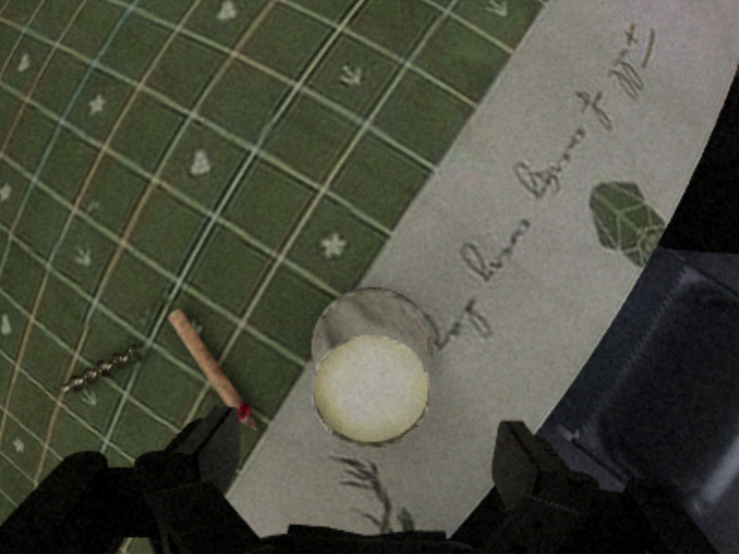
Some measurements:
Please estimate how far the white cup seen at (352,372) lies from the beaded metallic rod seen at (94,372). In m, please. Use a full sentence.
A straight line from the white cup seen at (352,372) to the beaded metallic rod seen at (94,372) would be 0.200 meters long.

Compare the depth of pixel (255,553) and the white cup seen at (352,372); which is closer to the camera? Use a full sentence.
Comparing how far pixel (255,553) and the white cup seen at (352,372) are from the camera, the nearer is pixel (255,553).

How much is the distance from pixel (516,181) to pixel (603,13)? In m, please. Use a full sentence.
The direct distance between pixel (516,181) and pixel (603,13) works out to 0.148 meters.

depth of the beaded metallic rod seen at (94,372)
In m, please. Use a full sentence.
The camera is separated from the beaded metallic rod seen at (94,372) by 0.266 meters.

